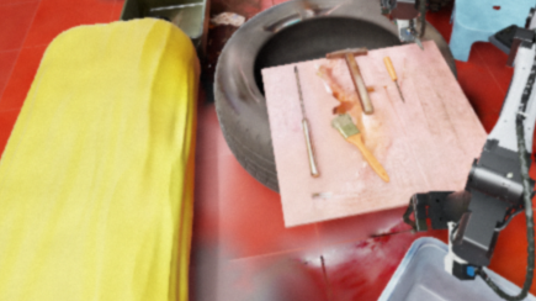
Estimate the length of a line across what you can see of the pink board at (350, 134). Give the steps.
True size ≈ 43.9 cm
Endpoints: (273, 148), (475, 113)
Size in pixels = √((475 - 273)² + (148 - 113)²) = 205 px
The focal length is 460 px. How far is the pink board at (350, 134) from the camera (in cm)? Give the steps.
Depth = focal length · true size / size in pixels = 460 · 43.9 / 205 = 98.5 cm
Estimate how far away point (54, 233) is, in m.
0.820
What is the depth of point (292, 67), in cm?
114.4
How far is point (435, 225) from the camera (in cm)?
78.4
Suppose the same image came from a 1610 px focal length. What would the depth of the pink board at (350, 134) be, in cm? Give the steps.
Depth = focal length · true size / size in pixels = 1610 · 43.9 / 205 = 344.8 cm
